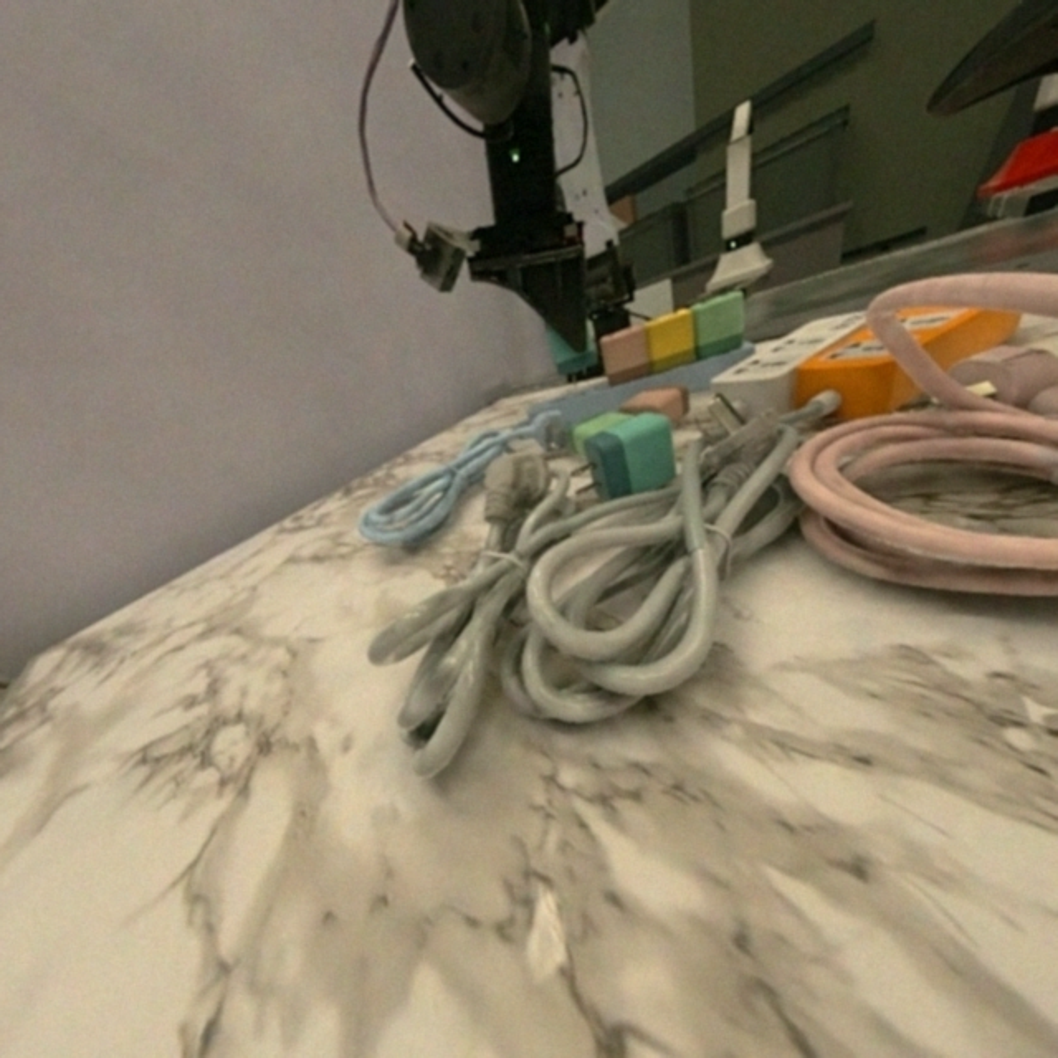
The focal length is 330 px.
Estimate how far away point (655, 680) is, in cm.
8.7
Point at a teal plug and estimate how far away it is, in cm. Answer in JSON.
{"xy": [566, 364], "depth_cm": 34.5}
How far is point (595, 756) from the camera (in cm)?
9.6
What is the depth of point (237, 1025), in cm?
7.4
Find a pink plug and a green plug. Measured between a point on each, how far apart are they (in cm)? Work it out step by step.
Pink plug: pixel (619, 347), depth ≈ 32.8 cm
Green plug: pixel (723, 319), depth ≈ 30.3 cm
Offset in the image plane ≈ 8.8 cm
Depth offset = 32.8 - 30.3 = 2.5 cm
Straight-line distance = sqrt(offset in the image plane^2 + depth offset^2) = sqrt(8.8^2 + 2.5^2) = 9.1 cm
